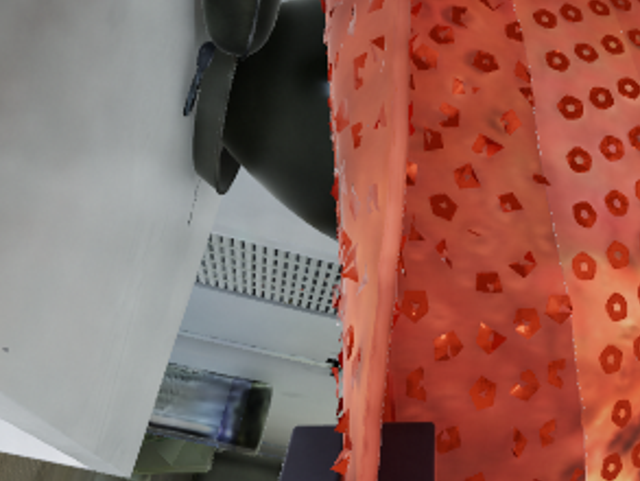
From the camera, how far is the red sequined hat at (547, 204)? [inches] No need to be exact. The z-distance from the camera to the red sequined hat at (547, 204) is 5 inches.
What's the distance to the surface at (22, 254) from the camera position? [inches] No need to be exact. The distance between the lens and the surface at (22, 254) is 12 inches.
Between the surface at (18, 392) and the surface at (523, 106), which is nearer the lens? Comparing how far the surface at (523, 106) and the surface at (18, 392) are from the camera, the nearer is the surface at (523, 106).
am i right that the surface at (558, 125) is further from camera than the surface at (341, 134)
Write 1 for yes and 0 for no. 1
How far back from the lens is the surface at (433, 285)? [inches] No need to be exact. Judging by eye, the surface at (433, 285) is 4 inches from the camera.
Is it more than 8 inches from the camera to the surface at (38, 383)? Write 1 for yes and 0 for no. 1
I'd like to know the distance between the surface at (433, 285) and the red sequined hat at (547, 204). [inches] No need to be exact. The estimated distance from the red sequined hat at (547, 204) to the surface at (433, 285) is 1 inch.
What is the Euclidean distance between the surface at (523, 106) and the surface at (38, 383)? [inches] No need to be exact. In the real scene, the surface at (523, 106) and the surface at (38, 383) are separated by 12 inches, point to point.
